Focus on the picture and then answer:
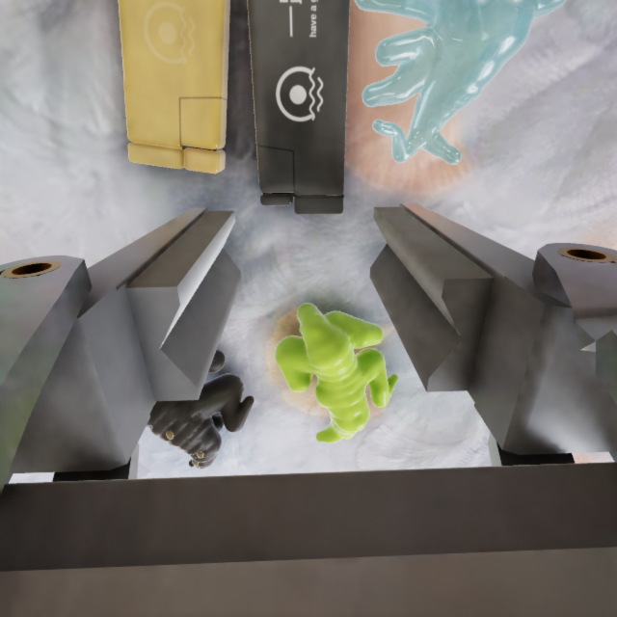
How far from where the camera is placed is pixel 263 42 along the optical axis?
8.7cm

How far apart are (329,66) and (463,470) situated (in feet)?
0.317

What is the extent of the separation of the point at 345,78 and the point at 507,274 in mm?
68

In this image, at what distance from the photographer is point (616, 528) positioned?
0.019m

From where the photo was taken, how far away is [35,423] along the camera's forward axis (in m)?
0.048

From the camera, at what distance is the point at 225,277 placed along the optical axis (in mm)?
98

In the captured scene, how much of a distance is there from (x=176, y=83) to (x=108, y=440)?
8.4cm

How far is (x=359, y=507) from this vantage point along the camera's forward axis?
0.021 meters

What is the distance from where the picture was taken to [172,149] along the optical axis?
97 millimetres

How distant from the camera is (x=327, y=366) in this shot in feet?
0.364

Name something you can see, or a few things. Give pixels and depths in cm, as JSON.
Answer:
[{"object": "black rectangular box", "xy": [311, 44], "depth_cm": 8.8}, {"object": "light blue animal toy", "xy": [438, 49], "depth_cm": 8.5}, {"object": "lime green animal toy", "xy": [321, 337], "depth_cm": 11.2}, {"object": "gold lighter", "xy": [161, 68], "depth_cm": 8.9}]

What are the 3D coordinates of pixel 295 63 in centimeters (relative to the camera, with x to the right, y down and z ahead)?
(-0.3, -6.0, 8.9)

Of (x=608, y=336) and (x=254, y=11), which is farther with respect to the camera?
(x=254, y=11)

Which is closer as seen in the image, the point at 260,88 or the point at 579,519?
the point at 579,519

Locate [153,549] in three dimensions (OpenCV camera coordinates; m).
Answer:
(-0.008, 0.012, 0.019)

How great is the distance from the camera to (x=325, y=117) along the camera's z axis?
9.5 centimetres

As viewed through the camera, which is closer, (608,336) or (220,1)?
(608,336)

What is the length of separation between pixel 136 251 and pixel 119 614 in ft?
0.198
